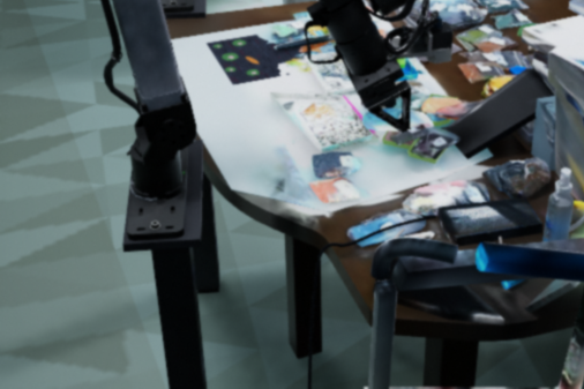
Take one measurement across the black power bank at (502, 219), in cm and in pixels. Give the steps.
Physical span: about 12.5 cm
Opposite edges: (442, 227), (536, 215)
Span in pixels = sqrt((536 - 442)^2 + (227 - 215)^2) = 95 px
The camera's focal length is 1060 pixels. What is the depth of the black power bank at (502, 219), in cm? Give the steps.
Distance from the camera = focal length * physical span / span in pixels = 1060 * 12.5 / 95 = 139.5 cm
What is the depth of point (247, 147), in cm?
149.8
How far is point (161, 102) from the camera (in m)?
1.288
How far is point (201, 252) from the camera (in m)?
2.221
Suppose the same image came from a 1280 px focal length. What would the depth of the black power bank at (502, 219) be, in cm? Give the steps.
Distance from the camera = focal length * physical span / span in pixels = 1280 * 12.5 / 95 = 168.4 cm
